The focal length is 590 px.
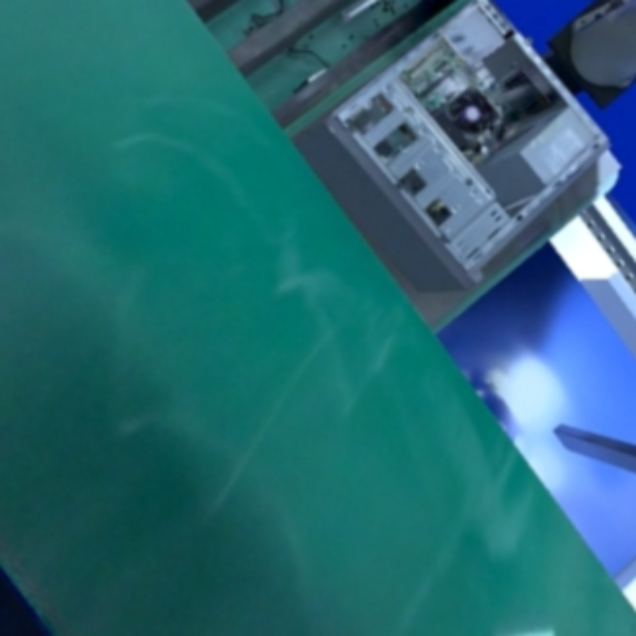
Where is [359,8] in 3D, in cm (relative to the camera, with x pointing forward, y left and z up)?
(122.9, -8.4, 67.6)

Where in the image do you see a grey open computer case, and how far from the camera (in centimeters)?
(414, 147), 100.4 centimeters

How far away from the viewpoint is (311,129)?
3.632 ft

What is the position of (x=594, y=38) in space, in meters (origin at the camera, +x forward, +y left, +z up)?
(1.329, -0.577, 0.618)

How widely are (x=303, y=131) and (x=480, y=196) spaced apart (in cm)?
33.8

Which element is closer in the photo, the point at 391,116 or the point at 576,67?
the point at 391,116

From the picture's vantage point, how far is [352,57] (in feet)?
3.71

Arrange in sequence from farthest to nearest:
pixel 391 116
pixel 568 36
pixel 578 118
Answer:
1. pixel 568 36
2. pixel 578 118
3. pixel 391 116

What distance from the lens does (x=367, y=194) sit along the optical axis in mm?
1021

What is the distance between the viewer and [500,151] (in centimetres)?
116.0

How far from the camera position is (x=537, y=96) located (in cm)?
108.9

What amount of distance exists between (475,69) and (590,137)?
0.24 metres

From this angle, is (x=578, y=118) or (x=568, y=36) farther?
(x=568, y=36)

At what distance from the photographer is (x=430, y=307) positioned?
1.19 meters

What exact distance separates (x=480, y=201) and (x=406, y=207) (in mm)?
140

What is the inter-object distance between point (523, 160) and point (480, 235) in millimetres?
154

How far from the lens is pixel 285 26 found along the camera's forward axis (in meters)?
1.09

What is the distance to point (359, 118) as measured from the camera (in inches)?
39.68
